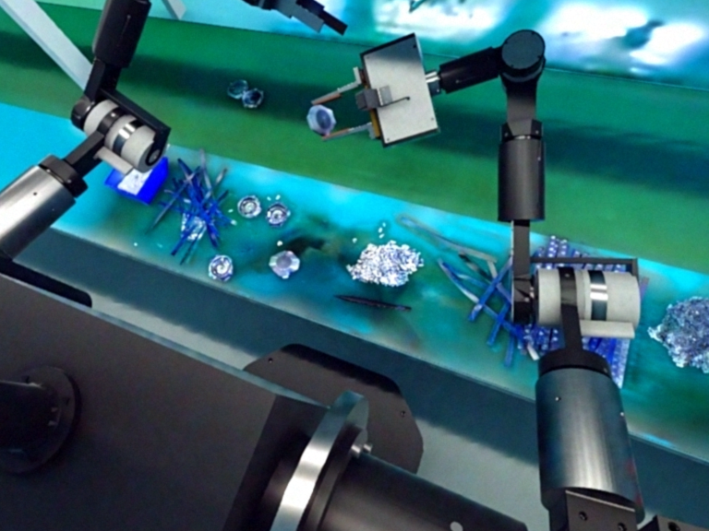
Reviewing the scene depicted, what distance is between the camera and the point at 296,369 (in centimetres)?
123.3

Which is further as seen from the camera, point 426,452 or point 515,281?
point 426,452

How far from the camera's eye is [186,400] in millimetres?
311

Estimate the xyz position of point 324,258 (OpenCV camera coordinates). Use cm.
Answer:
(-5.8, -1.4, 85.4)

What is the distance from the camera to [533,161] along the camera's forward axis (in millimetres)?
621

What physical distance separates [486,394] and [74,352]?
1.317 m

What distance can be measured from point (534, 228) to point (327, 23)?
19.38 inches

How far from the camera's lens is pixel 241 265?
34.41 inches

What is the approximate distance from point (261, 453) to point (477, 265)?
23.03 inches

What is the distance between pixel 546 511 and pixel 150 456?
1340 millimetres

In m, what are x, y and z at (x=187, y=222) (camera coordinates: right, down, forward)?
(-0.348, -0.090, 0.914)

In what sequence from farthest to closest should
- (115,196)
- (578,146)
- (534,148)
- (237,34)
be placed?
1. (237,34)
2. (115,196)
3. (578,146)
4. (534,148)

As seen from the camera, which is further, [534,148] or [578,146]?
[578,146]

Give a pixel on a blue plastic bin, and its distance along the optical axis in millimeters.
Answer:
(113, 181), 955 millimeters

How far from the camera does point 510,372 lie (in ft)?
2.428

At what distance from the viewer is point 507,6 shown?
3.281ft

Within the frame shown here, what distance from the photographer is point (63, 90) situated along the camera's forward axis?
3.722 ft

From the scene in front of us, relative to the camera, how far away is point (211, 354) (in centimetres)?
162.0
